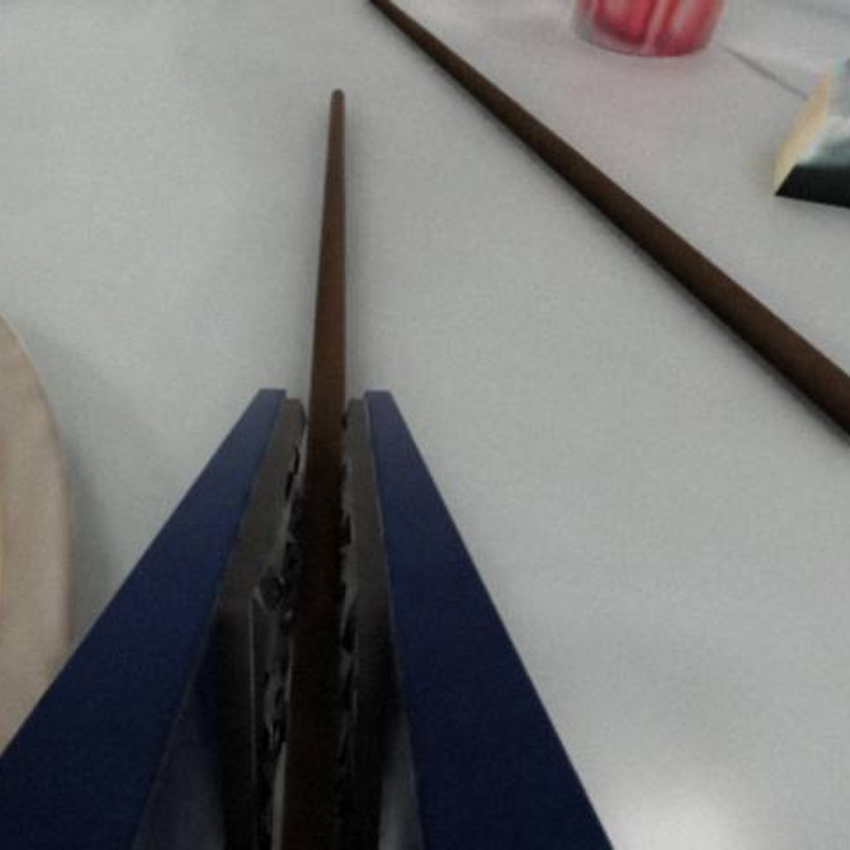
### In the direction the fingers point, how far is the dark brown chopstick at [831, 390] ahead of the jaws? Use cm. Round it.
3 centimetres

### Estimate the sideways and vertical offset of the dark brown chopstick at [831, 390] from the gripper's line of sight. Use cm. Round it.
9 centimetres to the right; 1 centimetre up

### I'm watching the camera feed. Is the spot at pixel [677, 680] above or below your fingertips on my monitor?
below

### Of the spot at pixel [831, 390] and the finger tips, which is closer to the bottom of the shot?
the finger tips

